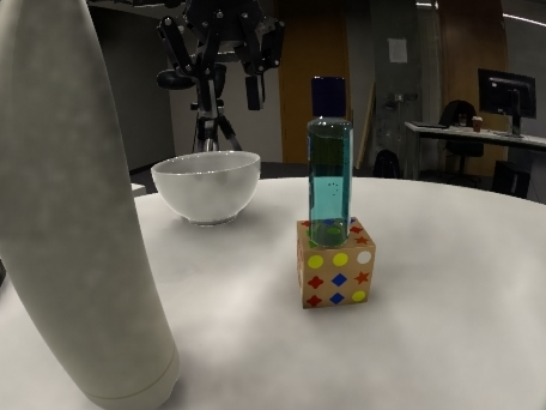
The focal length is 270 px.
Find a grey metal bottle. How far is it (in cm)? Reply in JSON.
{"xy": [50, 44], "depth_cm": 6.1}
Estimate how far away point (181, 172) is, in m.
0.423
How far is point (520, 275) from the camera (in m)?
0.180
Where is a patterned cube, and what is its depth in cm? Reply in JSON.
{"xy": [333, 265], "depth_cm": 18.6}
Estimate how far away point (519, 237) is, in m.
0.242
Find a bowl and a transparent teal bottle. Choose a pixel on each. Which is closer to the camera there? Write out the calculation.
Bowl: at (214, 200), depth ≈ 32.0 cm
Transparent teal bottle: at (334, 167), depth ≈ 16.5 cm
Comparison: 16.5 < 32.0
Answer: transparent teal bottle
